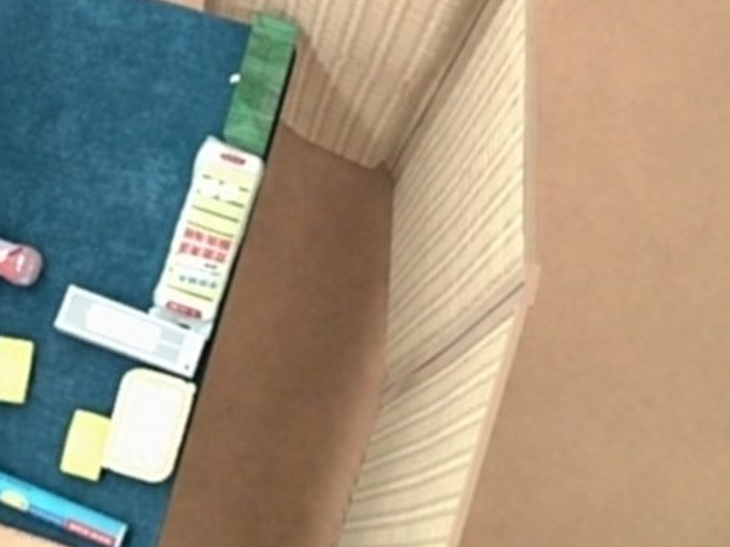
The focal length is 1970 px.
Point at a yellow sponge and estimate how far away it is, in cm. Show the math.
Location: (13, 352)
Edges: (4, 401), (14, 340)
Span in pixels = sqrt((14 - 4)^2 + (401 - 340)^2) = 62 px
Real span: about 11.0 cm
Depth = focal length * real span / span in pixels = 1970 * 11.0 / 62 = 349.5 cm
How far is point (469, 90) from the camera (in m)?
3.225
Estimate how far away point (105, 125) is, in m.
3.660
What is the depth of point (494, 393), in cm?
257.0
